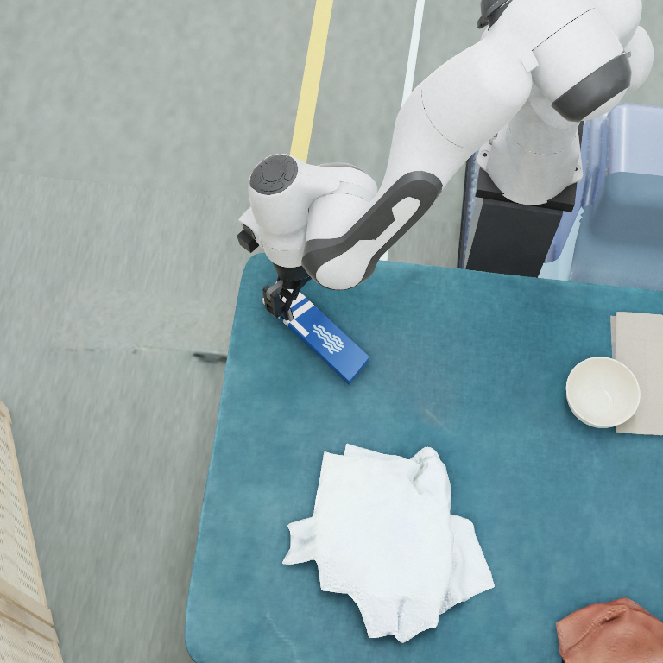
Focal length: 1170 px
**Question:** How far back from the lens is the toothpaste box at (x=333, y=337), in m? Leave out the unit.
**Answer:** 1.93

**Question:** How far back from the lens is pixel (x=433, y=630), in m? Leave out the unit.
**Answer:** 1.76

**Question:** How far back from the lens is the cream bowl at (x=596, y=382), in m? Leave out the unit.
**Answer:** 1.91

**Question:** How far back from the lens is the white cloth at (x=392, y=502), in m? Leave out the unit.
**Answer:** 1.79

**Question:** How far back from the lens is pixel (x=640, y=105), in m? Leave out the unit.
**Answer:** 2.10

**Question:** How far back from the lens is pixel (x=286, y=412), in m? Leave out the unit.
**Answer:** 1.90

